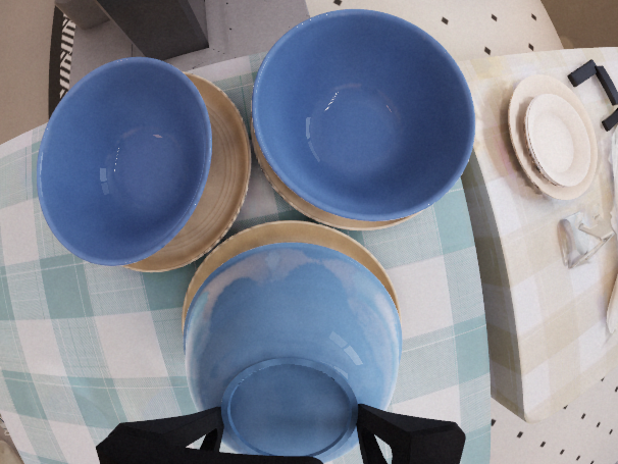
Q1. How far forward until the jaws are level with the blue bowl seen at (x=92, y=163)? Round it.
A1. The blue bowl seen at (x=92, y=163) is 12 cm ahead.

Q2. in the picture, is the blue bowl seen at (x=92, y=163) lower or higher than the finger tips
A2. In the picture, the blue bowl seen at (x=92, y=163) appears higher than the finger tips.

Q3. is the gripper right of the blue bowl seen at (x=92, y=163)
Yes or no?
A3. yes

